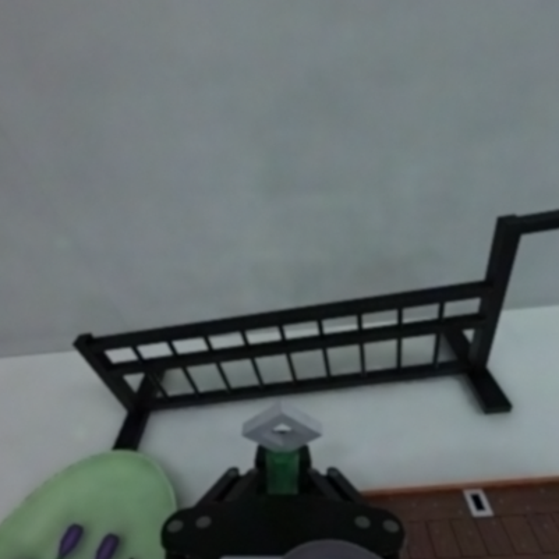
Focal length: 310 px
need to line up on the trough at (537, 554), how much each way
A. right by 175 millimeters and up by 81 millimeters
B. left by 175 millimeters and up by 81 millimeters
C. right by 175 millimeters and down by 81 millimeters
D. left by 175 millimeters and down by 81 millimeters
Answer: C.
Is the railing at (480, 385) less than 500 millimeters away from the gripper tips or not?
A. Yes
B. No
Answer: A.
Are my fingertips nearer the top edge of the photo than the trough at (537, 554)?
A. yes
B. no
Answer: A.
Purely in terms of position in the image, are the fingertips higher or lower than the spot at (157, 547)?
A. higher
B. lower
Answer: A.
